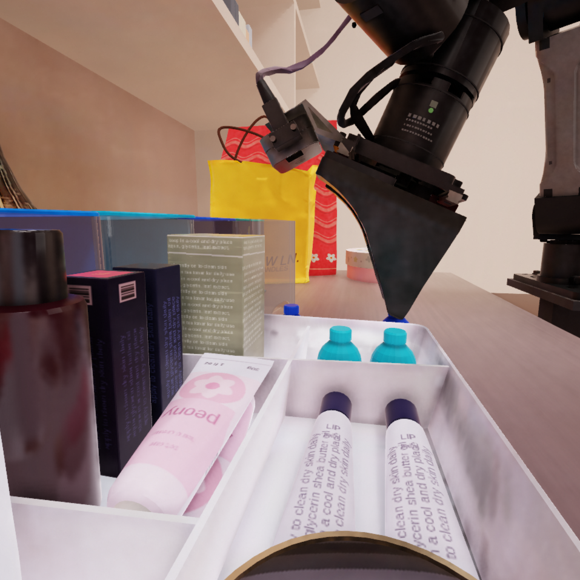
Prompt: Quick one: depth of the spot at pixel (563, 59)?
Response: The camera is separated from the spot at pixel (563, 59) by 401 mm.

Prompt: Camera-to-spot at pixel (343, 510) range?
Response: Measured from the camera, the spot at pixel (343, 510) is 118 mm away.

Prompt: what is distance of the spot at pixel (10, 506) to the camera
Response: Seen from the camera, the spot at pixel (10, 506) lies at a depth of 70 mm.

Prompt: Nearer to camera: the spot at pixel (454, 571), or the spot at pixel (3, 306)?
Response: Of the spot at pixel (454, 571) and the spot at pixel (3, 306), the lower depth value goes to the spot at pixel (454, 571).

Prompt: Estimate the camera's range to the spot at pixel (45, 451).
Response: The z-distance from the camera to the spot at pixel (45, 451) is 105 mm.

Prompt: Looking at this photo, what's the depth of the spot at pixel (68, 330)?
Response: Looking through the camera, the spot at pixel (68, 330) is about 105 mm away.

